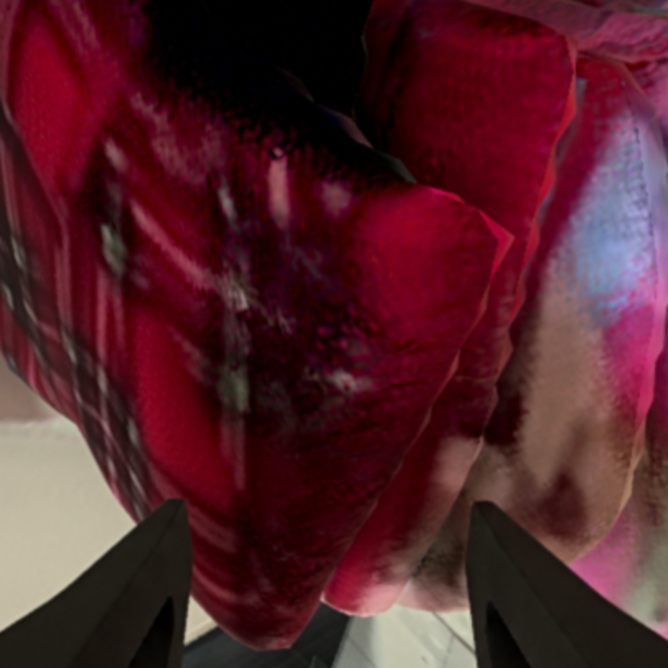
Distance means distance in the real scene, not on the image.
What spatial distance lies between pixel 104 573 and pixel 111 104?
0.229 ft

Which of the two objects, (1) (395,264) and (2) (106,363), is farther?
(2) (106,363)

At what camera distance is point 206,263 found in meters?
0.108

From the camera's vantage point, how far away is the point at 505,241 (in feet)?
0.285

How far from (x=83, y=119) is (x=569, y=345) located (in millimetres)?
92

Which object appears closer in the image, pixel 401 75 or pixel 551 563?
pixel 551 563

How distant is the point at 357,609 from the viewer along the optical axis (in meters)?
0.185

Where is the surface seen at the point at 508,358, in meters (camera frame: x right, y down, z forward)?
(0.032, 0.005, 0.138)

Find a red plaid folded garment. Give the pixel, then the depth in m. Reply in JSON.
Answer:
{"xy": [119, 198], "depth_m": 0.119}

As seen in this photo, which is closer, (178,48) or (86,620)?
(86,620)

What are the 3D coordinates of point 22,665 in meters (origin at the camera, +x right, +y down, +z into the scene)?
(-0.028, 0.030, 0.064)

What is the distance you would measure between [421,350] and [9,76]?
94 millimetres

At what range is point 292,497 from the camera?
0.380 ft

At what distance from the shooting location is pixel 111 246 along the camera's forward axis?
0.126 m

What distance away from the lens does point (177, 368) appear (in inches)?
4.90

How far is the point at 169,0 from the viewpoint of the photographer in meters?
0.109

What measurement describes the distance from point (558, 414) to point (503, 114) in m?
0.059

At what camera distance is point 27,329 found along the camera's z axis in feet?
0.620
